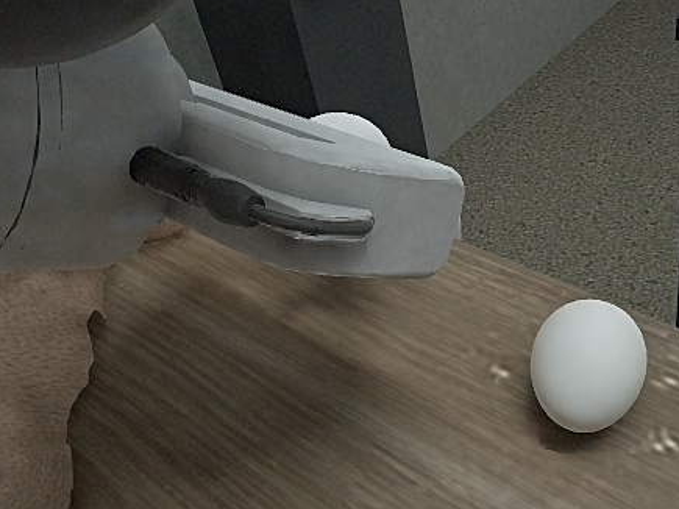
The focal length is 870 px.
The white egg seen at (609, 355) — depth? I need it in m.
0.318 meters.
Quick one: depth of the tan adhesive wrap seen at (14, 331)? I need it in m.
0.425 meters.
How far away does the point at (567, 422) sit from the point where this was shot? I need it in m.
0.322 meters.
What is the distance between the camera and the point at (339, 308)? I need it in m.
0.427 meters.
Please report the distance between the lens and the point at (492, 259). I need it in m.
0.430 meters.
